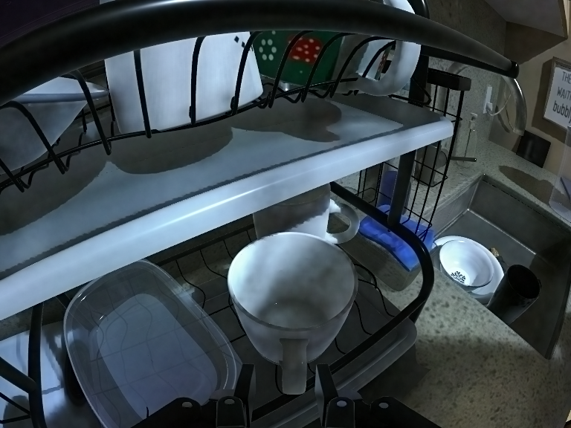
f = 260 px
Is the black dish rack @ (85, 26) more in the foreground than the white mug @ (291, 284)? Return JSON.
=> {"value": true}
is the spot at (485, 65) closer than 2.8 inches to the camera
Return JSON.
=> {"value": false}
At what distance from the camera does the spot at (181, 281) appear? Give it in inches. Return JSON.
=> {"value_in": 16.0}
